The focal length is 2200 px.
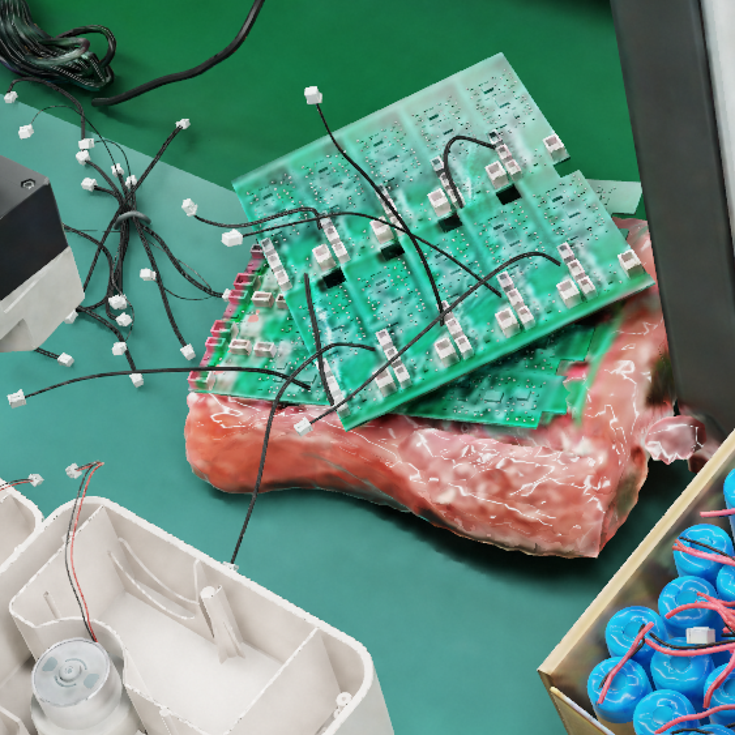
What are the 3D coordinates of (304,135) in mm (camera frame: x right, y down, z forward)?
(-27, -102, 962)

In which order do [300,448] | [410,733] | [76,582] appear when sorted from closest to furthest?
[76,582], [410,733], [300,448]

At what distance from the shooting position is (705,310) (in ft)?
2.297

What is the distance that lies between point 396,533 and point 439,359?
7.0 cm

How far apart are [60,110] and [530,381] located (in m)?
0.336

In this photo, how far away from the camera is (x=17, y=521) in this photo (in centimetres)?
79.8

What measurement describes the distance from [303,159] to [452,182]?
7.9cm

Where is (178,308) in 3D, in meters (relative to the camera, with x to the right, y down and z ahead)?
(-0.077, -0.024, 0.895)

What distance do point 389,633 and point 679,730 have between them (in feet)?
0.516

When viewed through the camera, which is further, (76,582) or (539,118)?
(539,118)

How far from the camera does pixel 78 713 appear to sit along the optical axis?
632 millimetres

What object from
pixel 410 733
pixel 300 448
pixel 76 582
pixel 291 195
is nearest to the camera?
pixel 76 582

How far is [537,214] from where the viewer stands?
0.795 metres

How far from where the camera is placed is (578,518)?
73.6cm

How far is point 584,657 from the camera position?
2.174 ft

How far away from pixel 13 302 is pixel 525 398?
22.6 cm

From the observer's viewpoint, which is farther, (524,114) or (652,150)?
(524,114)

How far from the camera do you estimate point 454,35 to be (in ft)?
3.255

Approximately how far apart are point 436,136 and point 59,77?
0.244 metres

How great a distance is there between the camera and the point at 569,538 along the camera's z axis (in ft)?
2.417

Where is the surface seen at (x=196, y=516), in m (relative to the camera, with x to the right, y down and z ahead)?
(-0.064, 0.055, 0.821)

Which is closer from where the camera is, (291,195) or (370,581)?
(370,581)

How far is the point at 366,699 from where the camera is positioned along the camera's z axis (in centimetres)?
61.0
